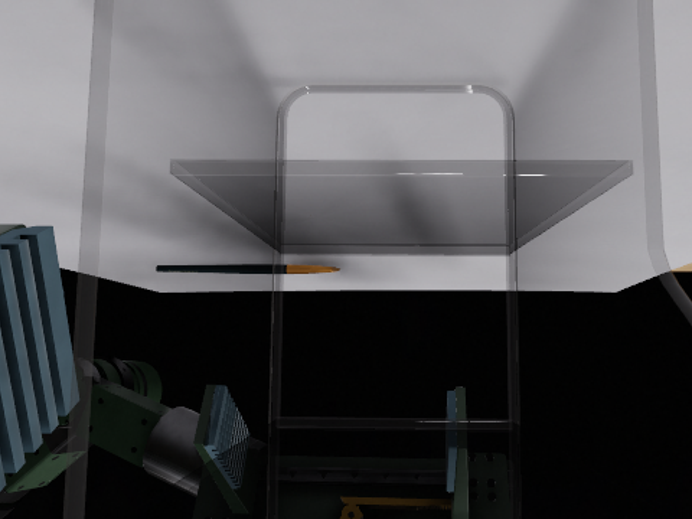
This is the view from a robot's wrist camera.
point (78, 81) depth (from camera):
17.1 cm
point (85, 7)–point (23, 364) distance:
8.6 cm
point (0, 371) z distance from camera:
7.2 cm
